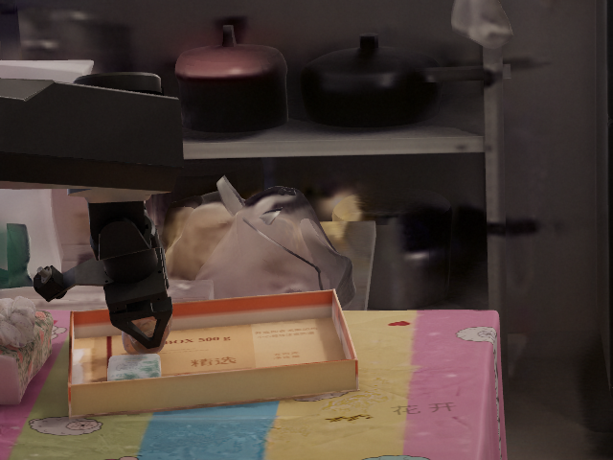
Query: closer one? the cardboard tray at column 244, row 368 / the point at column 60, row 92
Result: The nearer one is the point at column 60, row 92.
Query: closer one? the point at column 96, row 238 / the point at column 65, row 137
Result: The nearer one is the point at column 65, row 137.
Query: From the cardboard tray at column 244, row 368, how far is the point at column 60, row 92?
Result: 0.61 m or so.
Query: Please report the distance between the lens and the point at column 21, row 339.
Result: About 2.23 m.
